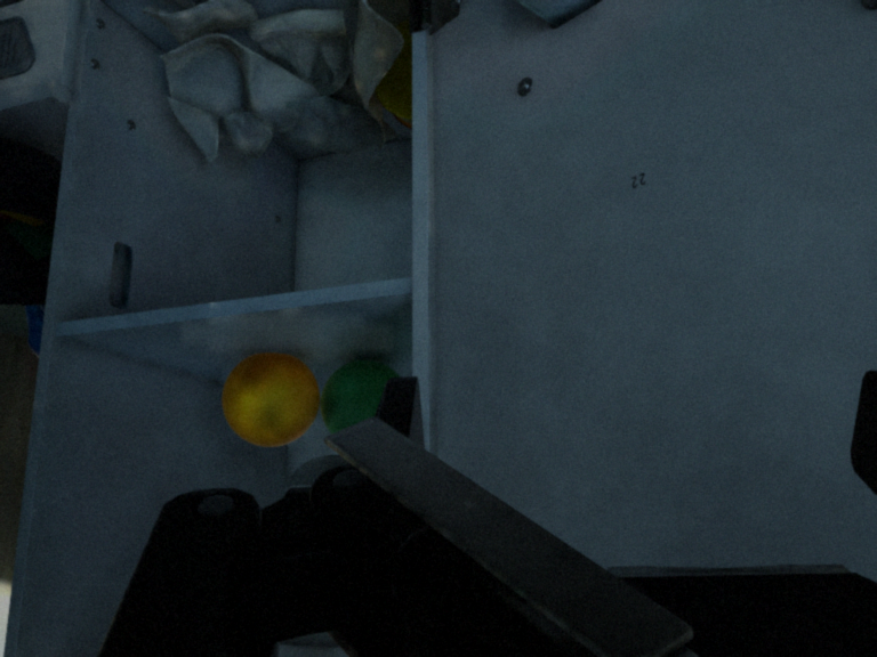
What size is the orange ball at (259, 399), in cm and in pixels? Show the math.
True size ≈ 6.4 cm
Opposite edges: (221, 399), (319, 399)
Size in pixels = 319 − 221 = 98 px
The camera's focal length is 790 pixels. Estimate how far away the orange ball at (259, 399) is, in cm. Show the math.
Distance from the camera = focal length × true size / size in pixels = 790 × 6.4 / 98 = 51.6 cm
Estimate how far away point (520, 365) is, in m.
0.348
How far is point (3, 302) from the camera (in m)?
0.643
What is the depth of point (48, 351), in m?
0.480
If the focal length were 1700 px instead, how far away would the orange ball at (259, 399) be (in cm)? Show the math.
Distance from the camera = focal length × true size / size in pixels = 1700 × 6.4 / 98 = 111.0 cm
